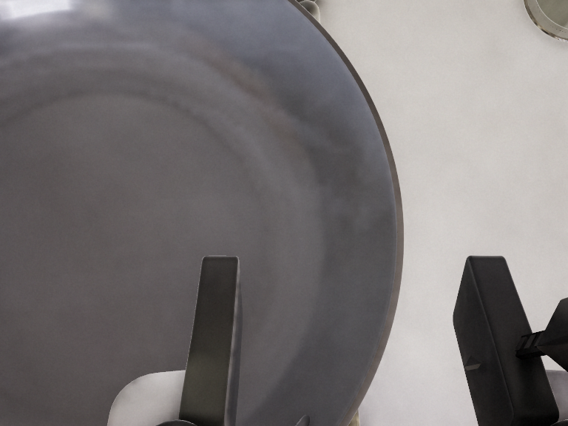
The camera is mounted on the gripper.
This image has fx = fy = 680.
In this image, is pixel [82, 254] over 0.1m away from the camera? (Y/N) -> Y
